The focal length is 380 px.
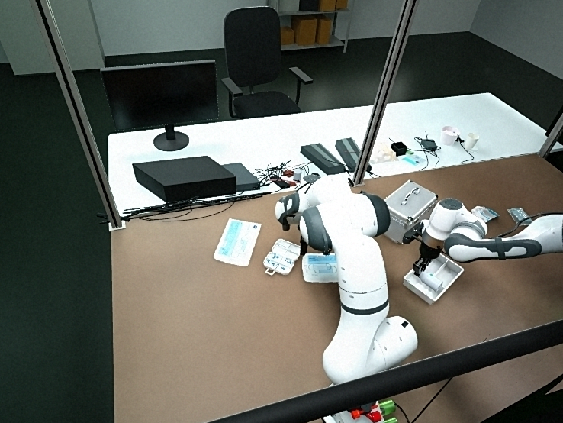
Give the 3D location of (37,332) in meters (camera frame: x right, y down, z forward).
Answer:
(-1.304, 0.647, 2.056)

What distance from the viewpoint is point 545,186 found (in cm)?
207.1

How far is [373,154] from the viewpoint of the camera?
6.979 feet

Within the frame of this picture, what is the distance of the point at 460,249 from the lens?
1180 mm

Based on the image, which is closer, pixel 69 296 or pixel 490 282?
pixel 490 282

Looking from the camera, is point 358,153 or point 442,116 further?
point 442,116

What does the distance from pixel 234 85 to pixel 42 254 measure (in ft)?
5.611

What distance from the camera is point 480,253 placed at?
1.160 meters

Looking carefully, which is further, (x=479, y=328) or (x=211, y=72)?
(x=211, y=72)

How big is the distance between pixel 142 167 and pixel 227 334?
3.026ft

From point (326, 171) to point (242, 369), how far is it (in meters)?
1.131

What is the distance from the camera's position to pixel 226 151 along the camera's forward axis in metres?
2.140

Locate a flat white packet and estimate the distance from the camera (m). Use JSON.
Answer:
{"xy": [239, 231], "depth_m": 1.675}

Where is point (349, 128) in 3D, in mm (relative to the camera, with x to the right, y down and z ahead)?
(422, -518, 2399)

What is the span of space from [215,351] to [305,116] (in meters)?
1.653

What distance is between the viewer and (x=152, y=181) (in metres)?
1.775

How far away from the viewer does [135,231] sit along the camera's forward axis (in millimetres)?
1657

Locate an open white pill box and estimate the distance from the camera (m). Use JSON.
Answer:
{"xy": [279, 262], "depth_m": 1.561}

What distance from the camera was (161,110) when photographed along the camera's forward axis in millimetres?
1995

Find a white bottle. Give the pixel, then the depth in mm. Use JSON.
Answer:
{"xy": [434, 285], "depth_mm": 1444}
